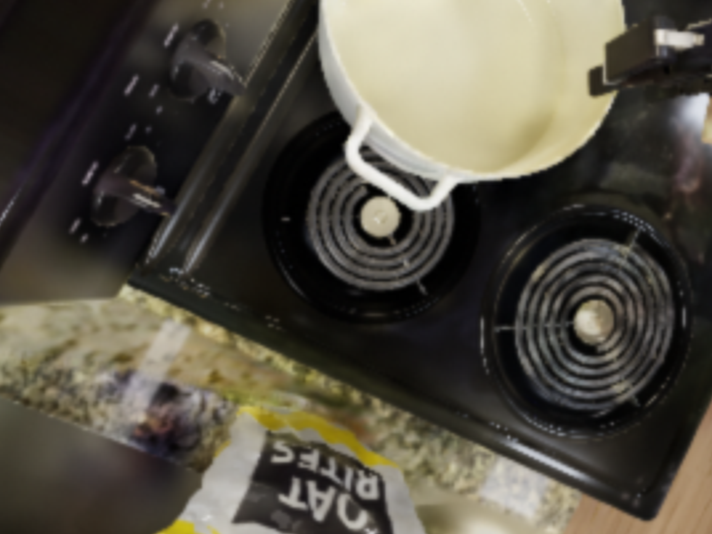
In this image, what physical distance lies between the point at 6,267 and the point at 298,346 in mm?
313

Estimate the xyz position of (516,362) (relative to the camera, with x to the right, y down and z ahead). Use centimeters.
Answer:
(16.4, 9.7, 65.2)

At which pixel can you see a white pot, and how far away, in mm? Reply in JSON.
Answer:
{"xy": [447, 70], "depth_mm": 568}

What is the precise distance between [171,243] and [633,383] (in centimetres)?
47.4

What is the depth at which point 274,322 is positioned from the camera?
1.946 feet

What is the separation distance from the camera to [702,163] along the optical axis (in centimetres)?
64.2

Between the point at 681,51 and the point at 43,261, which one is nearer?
the point at 43,261

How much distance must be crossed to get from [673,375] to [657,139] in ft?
0.818

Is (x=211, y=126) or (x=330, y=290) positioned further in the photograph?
(x=330, y=290)

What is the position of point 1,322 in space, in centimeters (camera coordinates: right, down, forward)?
(-28.8, 4.6, 61.8)

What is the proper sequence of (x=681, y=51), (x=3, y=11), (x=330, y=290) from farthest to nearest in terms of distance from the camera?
(x=330, y=290), (x=681, y=51), (x=3, y=11)

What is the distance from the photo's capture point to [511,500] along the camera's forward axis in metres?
0.695

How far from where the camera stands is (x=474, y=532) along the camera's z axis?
692 mm

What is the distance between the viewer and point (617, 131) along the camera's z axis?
24.65 inches

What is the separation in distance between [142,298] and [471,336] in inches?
11.71

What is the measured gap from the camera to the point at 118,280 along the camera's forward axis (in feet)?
1.387

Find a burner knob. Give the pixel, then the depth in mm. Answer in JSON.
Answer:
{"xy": [192, 59], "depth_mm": 334}

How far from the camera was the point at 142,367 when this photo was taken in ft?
2.085

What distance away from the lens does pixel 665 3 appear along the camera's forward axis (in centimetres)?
62.3
